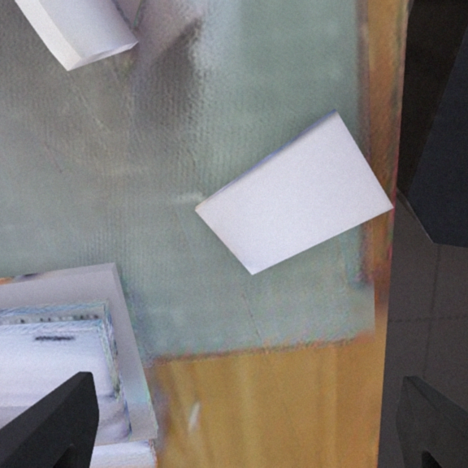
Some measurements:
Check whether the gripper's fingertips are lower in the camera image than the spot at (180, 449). No.
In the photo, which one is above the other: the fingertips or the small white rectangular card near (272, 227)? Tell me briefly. In the photo, the small white rectangular card near (272, 227) is above the fingertips.
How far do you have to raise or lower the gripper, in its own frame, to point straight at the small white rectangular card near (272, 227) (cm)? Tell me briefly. Target offset 1.9 centimeters up.
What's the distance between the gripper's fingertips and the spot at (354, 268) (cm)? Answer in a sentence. I'd put it at 6.4 centimeters.
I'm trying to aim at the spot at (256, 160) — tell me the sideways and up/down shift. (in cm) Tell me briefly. Approximately 0.3 centimeters to the right and 3.8 centimeters up.
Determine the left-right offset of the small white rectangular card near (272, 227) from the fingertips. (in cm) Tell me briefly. 0.8 centimeters to the right, approximately.
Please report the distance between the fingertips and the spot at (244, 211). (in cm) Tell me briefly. Roughly 5.4 centimeters.
